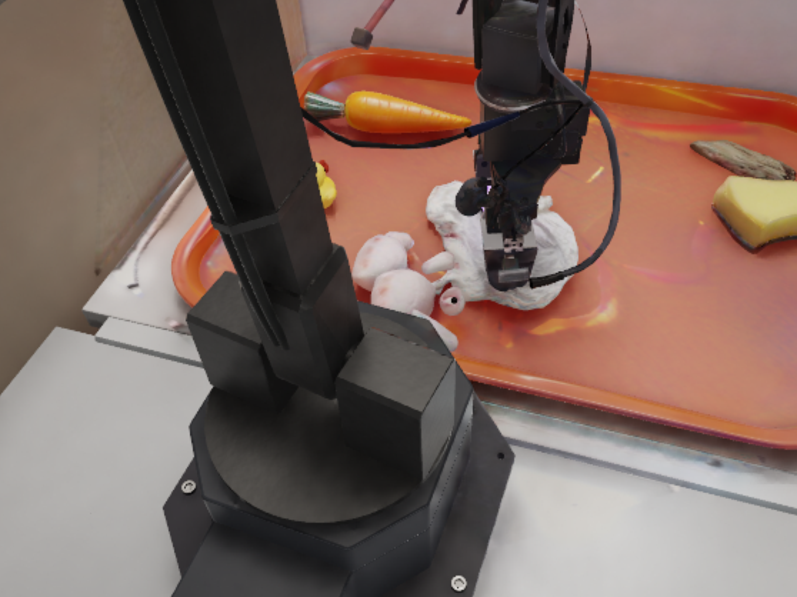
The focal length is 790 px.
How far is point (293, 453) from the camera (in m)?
0.312
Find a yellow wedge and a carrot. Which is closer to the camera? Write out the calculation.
Yellow wedge: pixel (742, 212), depth ≈ 48.2 cm
Carrot: pixel (369, 116), depth ≈ 57.5 cm
Comparison: 48.2 < 57.5
Closer to the camera: yellow wedge
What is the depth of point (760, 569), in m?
0.374
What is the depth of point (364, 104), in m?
0.574
